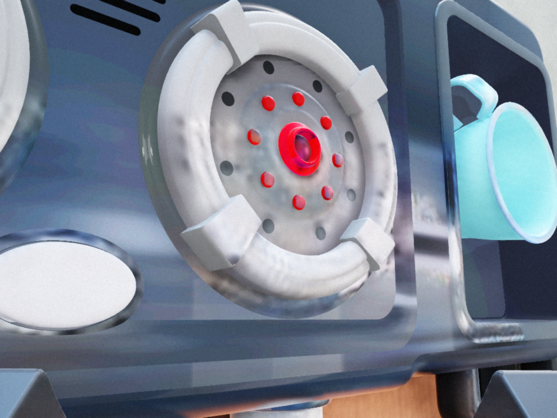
Of pixel (241, 308) and pixel (138, 400), the one nearer the lens is pixel (138, 400).
Given pixel (87, 85) and pixel (473, 377), the farther one from the lens is pixel (473, 377).
Taking depth into account, pixel (539, 337) and pixel (241, 308) are 152 mm apart.
Between pixel (35, 225) and pixel (539, 337), the one that comes first in depth is pixel (35, 225).
Along the camera's viewing axis, pixel (475, 241) is 257 mm out.
